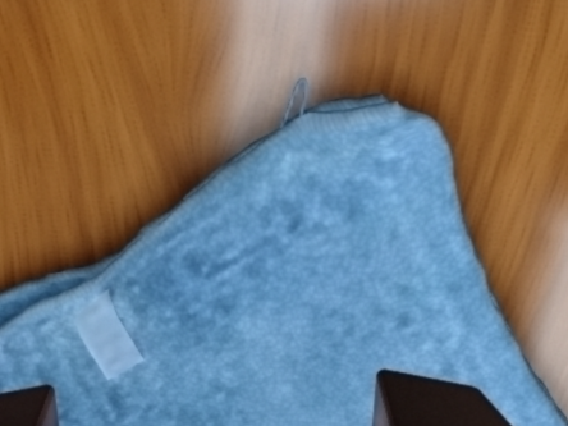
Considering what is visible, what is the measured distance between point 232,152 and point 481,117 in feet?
0.160

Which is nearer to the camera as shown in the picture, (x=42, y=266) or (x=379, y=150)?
(x=379, y=150)

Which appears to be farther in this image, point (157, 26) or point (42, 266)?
point (42, 266)

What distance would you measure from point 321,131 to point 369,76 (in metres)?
0.015

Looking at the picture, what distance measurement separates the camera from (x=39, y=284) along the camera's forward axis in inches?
6.55

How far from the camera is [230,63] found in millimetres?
150

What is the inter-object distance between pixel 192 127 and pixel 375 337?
0.186 ft

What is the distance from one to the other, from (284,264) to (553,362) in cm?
6.8

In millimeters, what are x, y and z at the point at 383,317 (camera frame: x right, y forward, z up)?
(20, 161, -21)

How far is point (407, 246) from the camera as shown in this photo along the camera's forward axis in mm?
154

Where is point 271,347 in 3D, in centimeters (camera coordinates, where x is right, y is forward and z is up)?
(-0.3, 16.4, -2.8)

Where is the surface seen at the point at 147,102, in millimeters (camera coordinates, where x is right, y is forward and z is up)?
(-27, 153, 21)

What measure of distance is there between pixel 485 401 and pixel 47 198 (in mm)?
111

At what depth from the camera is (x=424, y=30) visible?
0.147 meters

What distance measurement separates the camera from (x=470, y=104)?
0.501 ft

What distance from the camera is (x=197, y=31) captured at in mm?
147

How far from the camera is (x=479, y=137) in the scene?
0.511 feet

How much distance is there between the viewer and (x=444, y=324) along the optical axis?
0.531 ft

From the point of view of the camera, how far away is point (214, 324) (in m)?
0.162

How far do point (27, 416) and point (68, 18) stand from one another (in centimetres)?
9.2
